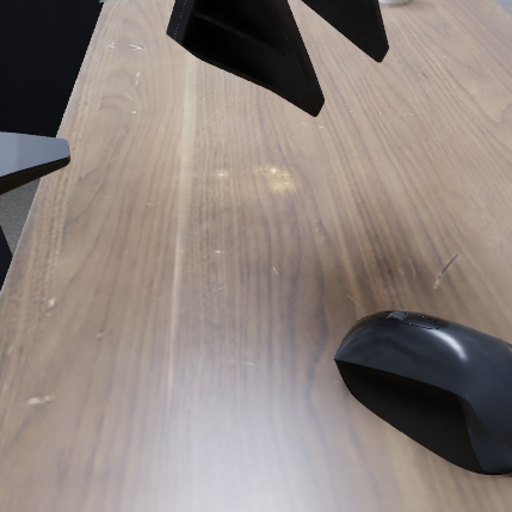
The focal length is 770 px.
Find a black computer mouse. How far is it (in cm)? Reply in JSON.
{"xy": [425, 399], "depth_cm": 36.4}
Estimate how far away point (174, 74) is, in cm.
76.0
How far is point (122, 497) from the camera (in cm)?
34.8
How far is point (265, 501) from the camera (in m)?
0.34
